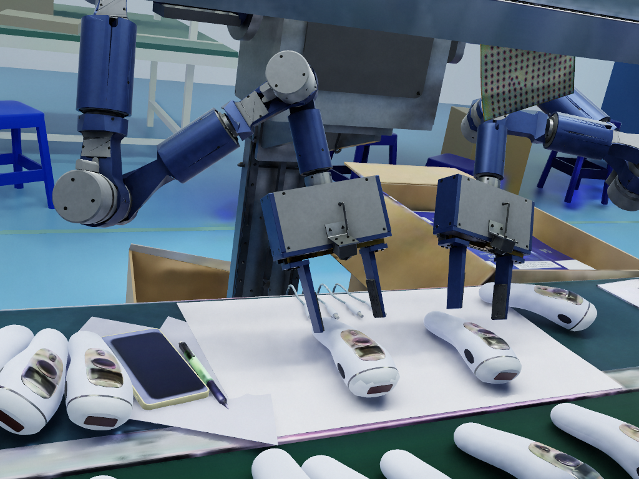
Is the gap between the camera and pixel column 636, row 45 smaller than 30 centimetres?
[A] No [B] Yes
[A]
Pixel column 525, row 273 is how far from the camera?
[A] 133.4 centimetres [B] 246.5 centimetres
[A]
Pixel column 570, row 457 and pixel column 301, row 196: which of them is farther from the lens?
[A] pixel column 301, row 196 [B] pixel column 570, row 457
[A]
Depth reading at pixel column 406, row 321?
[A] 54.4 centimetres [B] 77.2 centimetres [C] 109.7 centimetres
[C]
